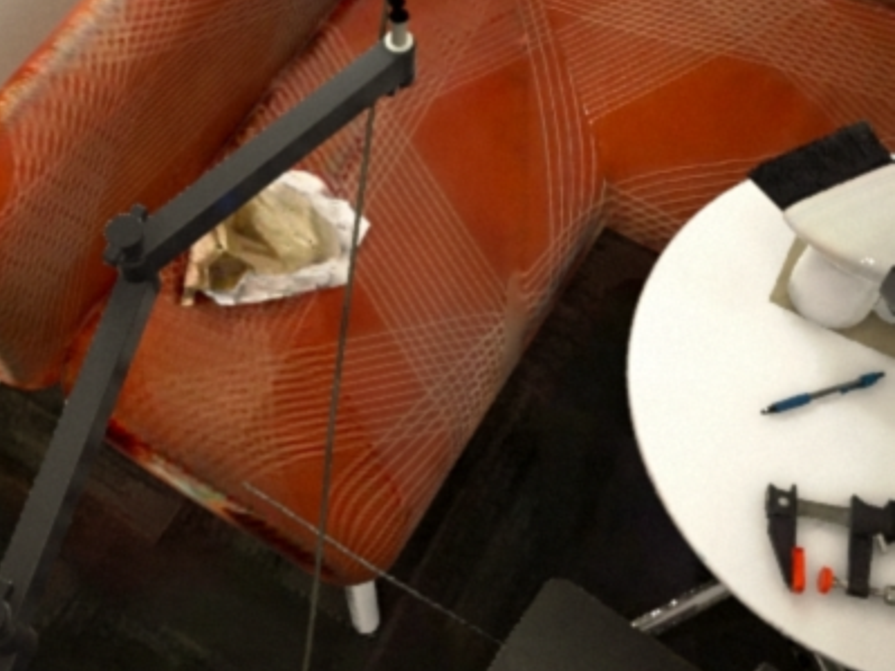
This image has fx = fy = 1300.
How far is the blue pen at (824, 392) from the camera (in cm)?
143.0
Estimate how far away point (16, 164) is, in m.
1.525
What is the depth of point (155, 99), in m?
1.701
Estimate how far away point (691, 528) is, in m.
1.313
